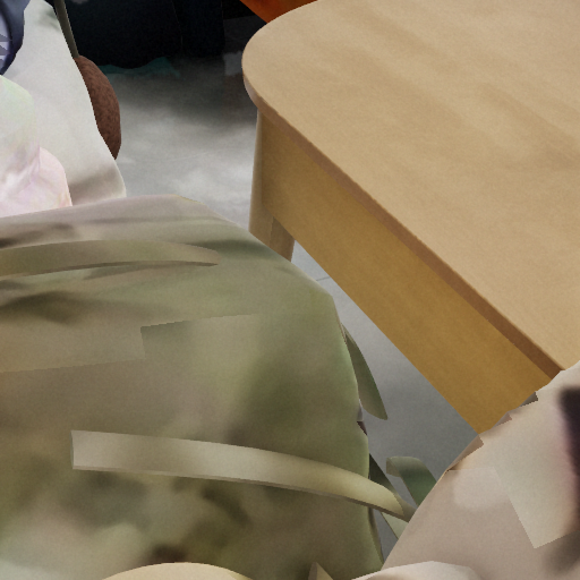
the spot at pixel (382,526) observed depth	103.3 cm
Euclidean the spot at pixel (579,403)–the spot at pixel (143,176)	138.8 cm
camera range to the spot at pixel (143,176)	159.9 cm
farther item, the spot at pixel (8,577) vs the spot at pixel (559,527)	The spot at pixel (8,577)
est. distance the spot at pixel (148,259) to the spot at pixel (459,480)	14.6 cm
